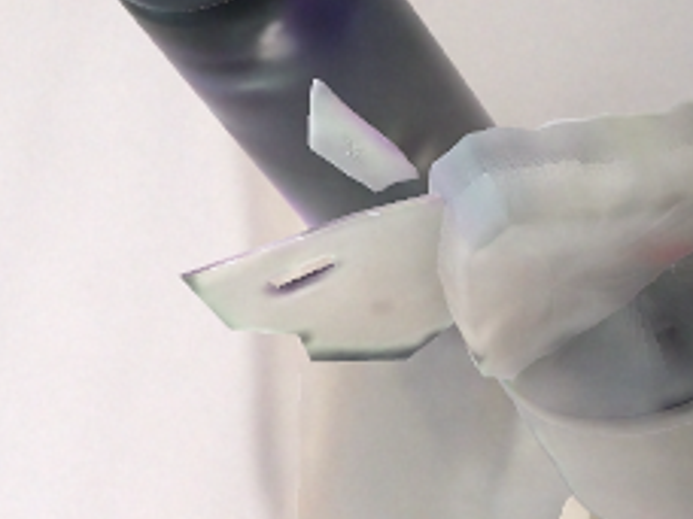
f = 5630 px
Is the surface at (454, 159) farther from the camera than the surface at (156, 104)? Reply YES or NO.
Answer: NO
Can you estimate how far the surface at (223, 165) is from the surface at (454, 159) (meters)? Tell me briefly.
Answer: Roughly 0.24 meters.
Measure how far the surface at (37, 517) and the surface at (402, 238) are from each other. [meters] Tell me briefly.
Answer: Just about 0.24 meters.
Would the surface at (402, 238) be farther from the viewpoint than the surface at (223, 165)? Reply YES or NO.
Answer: NO
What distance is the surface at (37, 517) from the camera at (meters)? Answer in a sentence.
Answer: It's roughly 1.70 meters from the lens.
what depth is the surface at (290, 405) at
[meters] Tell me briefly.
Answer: Approximately 1.68 meters.
